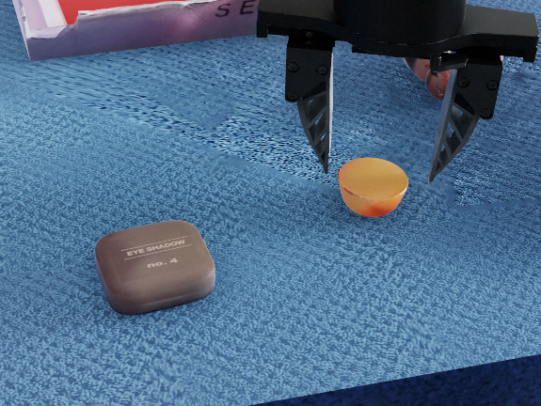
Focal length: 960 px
Query: distance camera the brown eyeshadow compact at pixel (173,253)
Measure in inches. Roughly is fine. Just the number.
Result: 19
Query: which one closer to camera, the spot at (465,390) or the orange half-dome at pixel (360,186)?
Result: spot at (465,390)
Query: I'd like the distance from the camera to the spot at (365,164). Measure in inches. Roughly is fine. Just the number.
Result: 21
Query: The spot at (312,90) is less than 9 inches from camera, true?
Result: No.
Query: Need depth of the spot at (363,390) from the camera. Measure in inches. Roughly is fine. Just the number.
Result: 17
Query: How much distance separates the camera from the spot at (447,56), in inches? Roughly is fine. Just the number.
Result: 18
Query: Let me know whether the spot at (111,244) is farther from the camera than 50 inches.
Result: No.
Query: How far from the orange half-dome at pixel (360,186) is the brown eyeshadow compact at pixel (173,253), in inches? Roughly is fine. Just the number.
Result: 4
